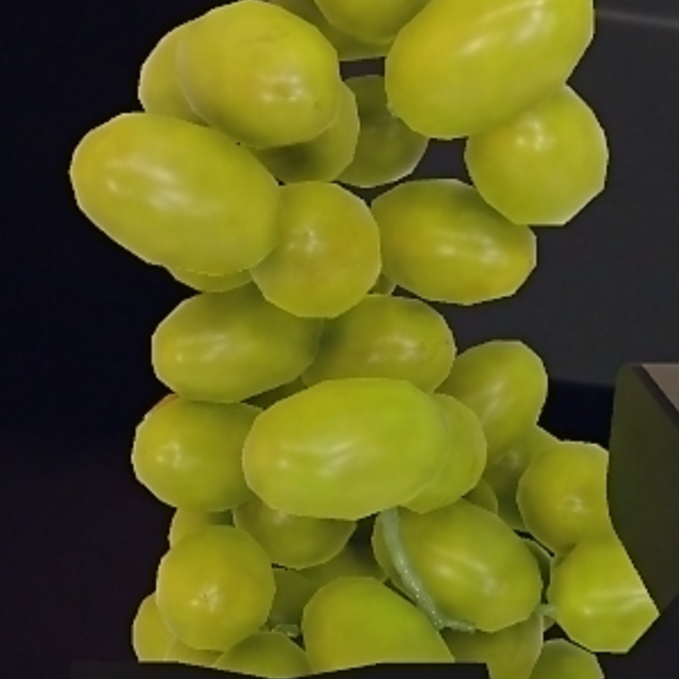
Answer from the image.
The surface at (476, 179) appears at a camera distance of 7 inches.
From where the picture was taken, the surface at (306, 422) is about 7 inches away.
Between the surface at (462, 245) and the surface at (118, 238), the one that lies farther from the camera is the surface at (462, 245).
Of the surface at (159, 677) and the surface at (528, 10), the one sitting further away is the surface at (528, 10).
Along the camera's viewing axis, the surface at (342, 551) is 9 inches out.
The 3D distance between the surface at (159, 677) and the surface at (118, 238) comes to 3 inches.
